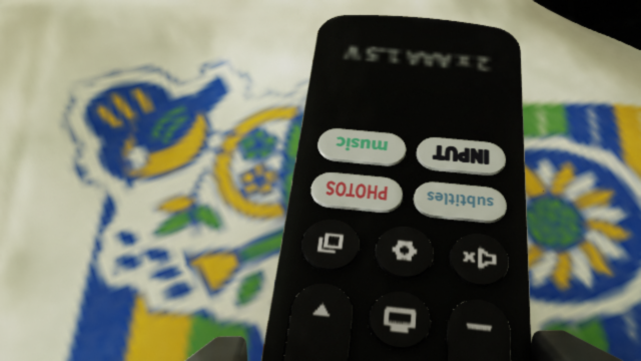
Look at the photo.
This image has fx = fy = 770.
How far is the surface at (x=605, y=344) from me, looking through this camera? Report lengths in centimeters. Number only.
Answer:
17.1
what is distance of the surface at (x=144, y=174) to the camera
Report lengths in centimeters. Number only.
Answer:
19.8
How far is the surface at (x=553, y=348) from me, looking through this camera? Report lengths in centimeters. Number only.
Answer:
9.7
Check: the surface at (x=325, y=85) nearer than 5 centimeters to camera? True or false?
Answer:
false
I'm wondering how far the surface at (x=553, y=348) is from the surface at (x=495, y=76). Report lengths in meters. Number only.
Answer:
0.054
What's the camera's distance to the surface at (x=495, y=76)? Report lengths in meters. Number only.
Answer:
0.134
